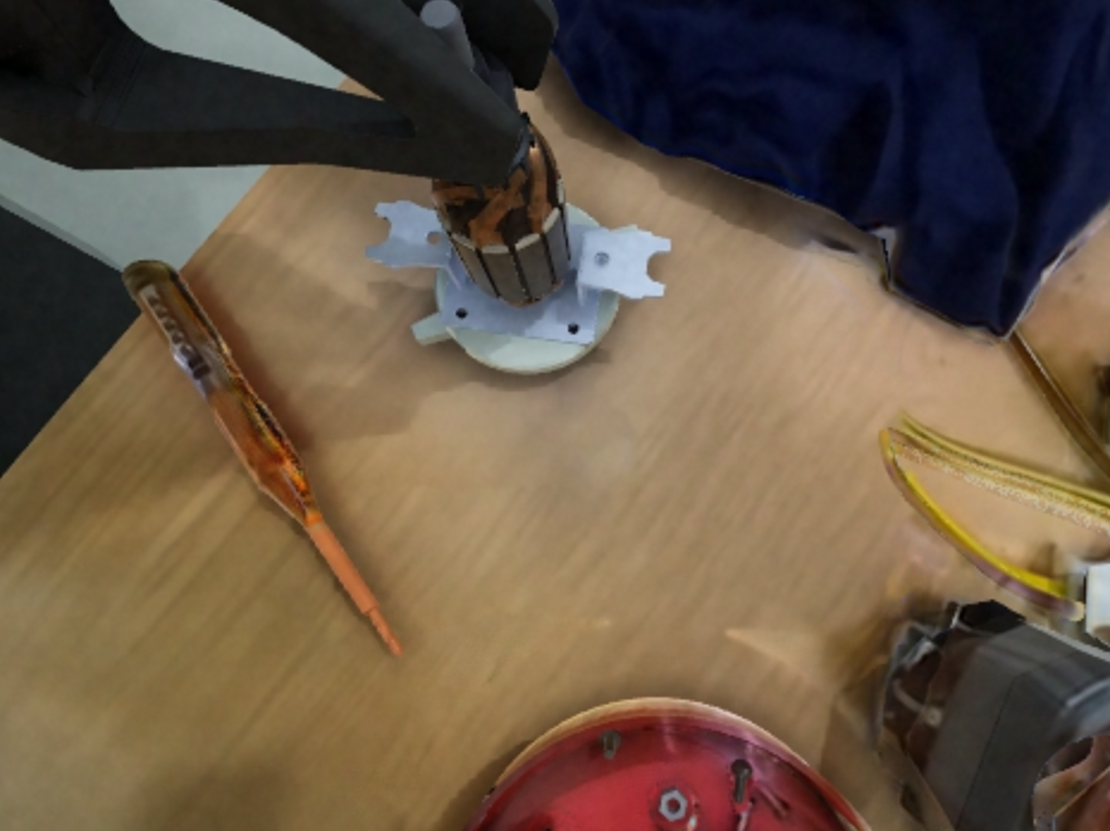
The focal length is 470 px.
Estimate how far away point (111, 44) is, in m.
0.07
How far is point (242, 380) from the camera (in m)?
0.14
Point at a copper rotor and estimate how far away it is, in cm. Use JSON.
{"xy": [504, 242], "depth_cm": 10.1}
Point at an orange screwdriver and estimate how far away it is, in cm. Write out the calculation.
Pixel: (211, 352)
Endpoints: (139, 260), (403, 654)
Span in the image = √((403 − 139)² + (654 − 260)²) = 474 px
Physical span ≈ 13.8 cm
Distance from the camera = focal length × physical span / span in the image = 470 × 13.8 / 474 = 13.7 cm
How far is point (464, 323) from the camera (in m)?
0.14
